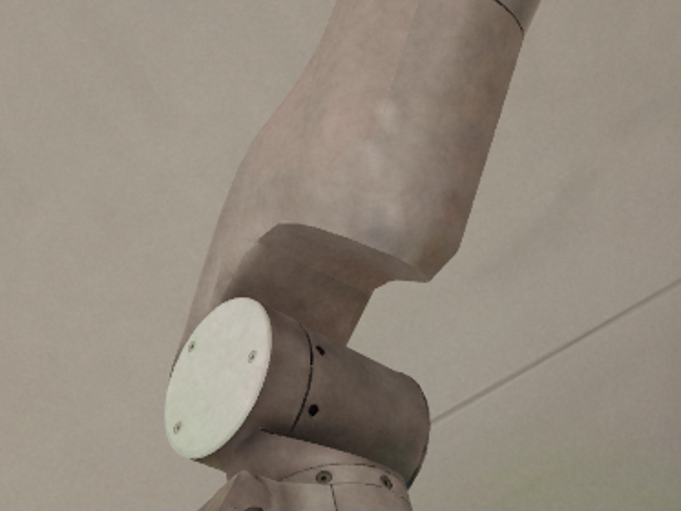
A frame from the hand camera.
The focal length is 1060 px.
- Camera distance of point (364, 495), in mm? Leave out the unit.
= 329
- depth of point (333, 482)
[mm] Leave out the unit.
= 331
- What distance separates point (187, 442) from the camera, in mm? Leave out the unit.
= 359
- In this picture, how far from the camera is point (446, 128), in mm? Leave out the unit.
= 379
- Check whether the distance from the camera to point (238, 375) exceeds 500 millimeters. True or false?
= False
